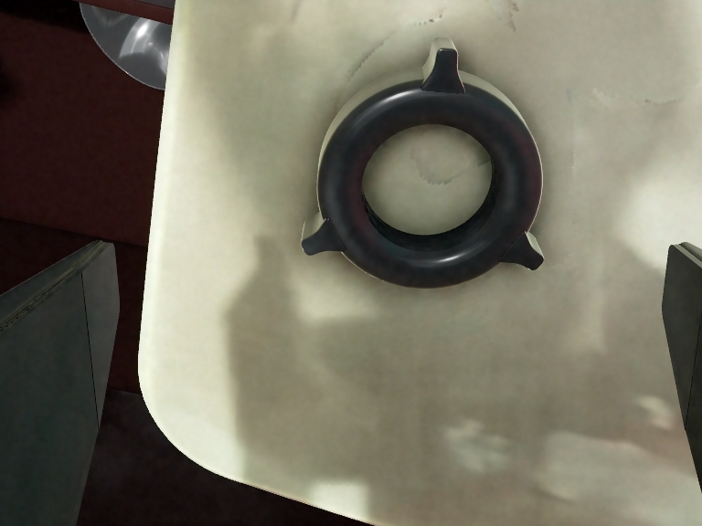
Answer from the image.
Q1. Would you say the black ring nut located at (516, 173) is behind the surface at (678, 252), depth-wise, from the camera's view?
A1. Yes

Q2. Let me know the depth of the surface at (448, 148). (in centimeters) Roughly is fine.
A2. 19 cm

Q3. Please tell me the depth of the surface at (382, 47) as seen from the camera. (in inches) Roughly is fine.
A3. 7 in

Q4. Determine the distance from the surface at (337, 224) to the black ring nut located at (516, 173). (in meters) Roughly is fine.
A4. 0.04 m

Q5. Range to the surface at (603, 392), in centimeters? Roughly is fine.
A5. 22 cm

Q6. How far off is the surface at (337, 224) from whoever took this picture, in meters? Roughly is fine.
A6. 0.19 m

